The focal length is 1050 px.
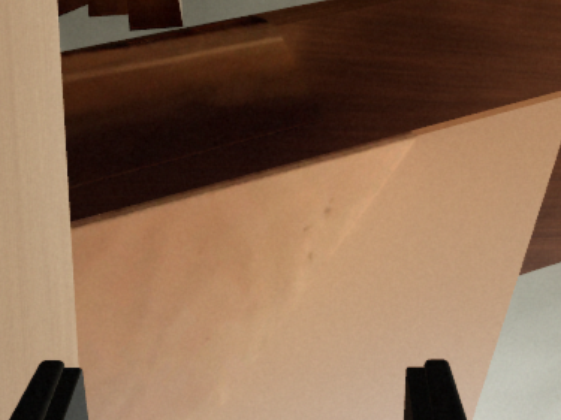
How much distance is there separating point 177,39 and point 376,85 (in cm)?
35.3

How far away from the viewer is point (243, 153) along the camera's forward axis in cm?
160.0

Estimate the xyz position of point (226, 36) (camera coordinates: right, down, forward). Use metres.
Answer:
(-0.072, -0.234, 1.423)

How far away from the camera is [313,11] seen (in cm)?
147.8

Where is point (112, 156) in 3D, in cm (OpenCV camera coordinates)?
(-23.6, -7.6, 149.2)

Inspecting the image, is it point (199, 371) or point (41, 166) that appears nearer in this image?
point (41, 166)

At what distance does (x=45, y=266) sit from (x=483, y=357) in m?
1.518

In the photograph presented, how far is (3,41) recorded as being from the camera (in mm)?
415

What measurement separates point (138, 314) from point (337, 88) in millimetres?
453

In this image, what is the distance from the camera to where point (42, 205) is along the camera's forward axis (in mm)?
497

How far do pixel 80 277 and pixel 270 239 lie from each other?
0.851 feet

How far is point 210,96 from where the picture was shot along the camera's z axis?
4.881 ft

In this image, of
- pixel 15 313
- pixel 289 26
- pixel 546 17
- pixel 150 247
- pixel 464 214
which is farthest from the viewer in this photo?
pixel 546 17

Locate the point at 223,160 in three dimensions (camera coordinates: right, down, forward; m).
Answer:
(-0.086, -0.075, 1.594)

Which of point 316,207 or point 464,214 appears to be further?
point 464,214

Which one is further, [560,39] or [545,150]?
[560,39]

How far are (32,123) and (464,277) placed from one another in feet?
4.217

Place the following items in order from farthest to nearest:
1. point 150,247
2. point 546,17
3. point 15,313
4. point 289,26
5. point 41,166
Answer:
point 546,17 → point 289,26 → point 150,247 → point 41,166 → point 15,313

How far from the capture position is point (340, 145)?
1.683 meters

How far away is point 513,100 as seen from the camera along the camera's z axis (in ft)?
5.873

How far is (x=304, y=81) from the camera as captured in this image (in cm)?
154.5

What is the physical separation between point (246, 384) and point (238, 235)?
374mm

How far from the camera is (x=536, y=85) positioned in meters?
1.786
